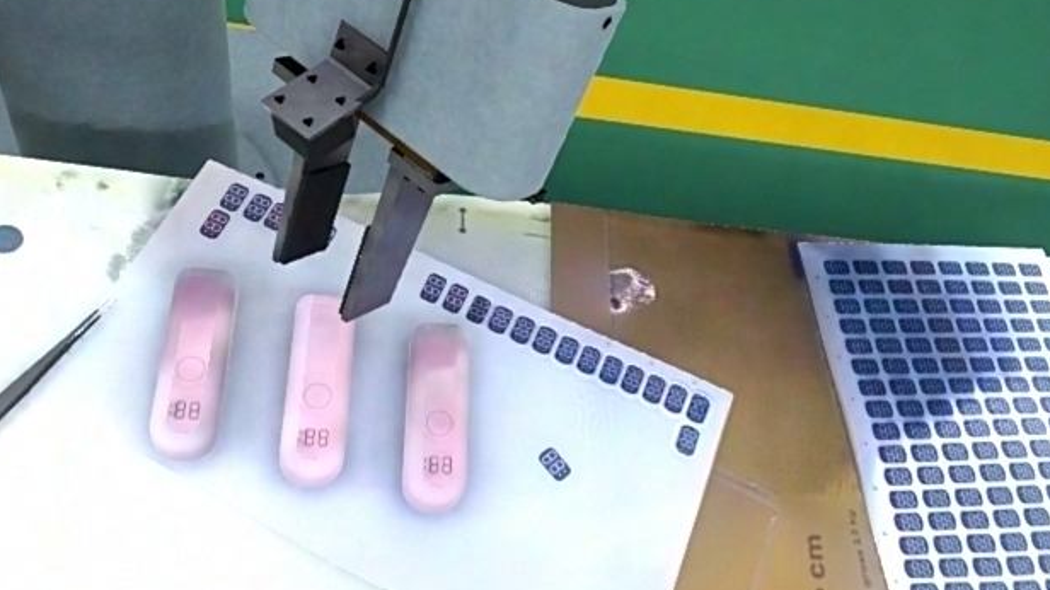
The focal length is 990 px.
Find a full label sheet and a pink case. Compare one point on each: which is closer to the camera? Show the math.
Full label sheet: pixel (1009, 413), depth ≈ 60.6 cm
Pink case: pixel (205, 372), depth ≈ 47.2 cm
Compare the depths: 47.2 < 60.6
Closer: pink case
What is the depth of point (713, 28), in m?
1.792
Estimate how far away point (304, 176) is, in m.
0.439
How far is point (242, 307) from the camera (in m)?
0.518
